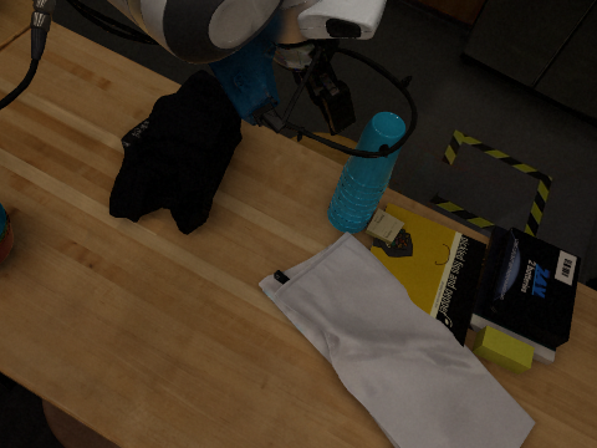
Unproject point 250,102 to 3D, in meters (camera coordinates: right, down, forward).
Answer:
(-0.044, -0.112, 0.474)

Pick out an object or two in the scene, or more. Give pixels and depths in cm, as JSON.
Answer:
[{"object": "black box", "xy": [540, 295], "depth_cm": 83.0}, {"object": "white folded cloth", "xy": [452, 408], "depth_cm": 74.3}, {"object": "black cloth", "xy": [169, 148], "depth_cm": 79.9}]

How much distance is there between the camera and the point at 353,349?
2.417 feet

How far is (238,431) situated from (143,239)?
335mm

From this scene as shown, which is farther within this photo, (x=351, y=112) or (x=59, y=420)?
(x=59, y=420)

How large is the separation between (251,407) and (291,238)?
0.285 meters

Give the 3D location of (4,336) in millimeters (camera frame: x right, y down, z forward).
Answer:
(-419, 160, 721)

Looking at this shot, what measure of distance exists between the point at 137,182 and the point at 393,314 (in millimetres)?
459

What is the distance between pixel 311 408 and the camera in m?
0.738

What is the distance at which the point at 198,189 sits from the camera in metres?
0.806

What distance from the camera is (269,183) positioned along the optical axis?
93.1 cm

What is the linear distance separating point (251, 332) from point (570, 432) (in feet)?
1.622

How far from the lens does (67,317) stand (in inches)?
29.48

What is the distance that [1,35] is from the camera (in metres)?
1.019

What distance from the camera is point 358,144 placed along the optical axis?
756 millimetres

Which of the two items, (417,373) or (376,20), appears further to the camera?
(417,373)

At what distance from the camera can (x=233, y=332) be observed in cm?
77.7

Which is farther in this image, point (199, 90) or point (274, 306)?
point (199, 90)
